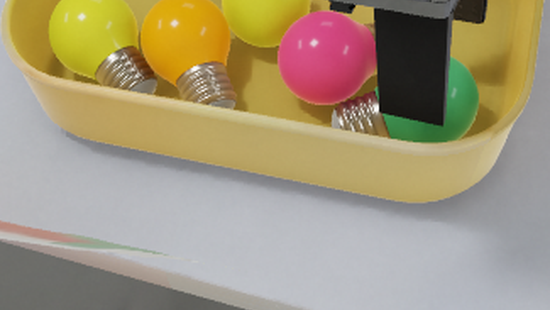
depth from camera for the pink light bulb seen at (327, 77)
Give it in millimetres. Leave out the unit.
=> 369
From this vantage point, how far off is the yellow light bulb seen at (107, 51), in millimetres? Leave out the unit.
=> 386
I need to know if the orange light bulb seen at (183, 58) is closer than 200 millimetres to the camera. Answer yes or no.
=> no
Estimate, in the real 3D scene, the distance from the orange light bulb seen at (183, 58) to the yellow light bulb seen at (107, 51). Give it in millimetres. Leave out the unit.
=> 38
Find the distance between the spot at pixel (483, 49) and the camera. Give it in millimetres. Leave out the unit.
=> 414
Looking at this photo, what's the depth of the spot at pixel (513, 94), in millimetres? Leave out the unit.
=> 364
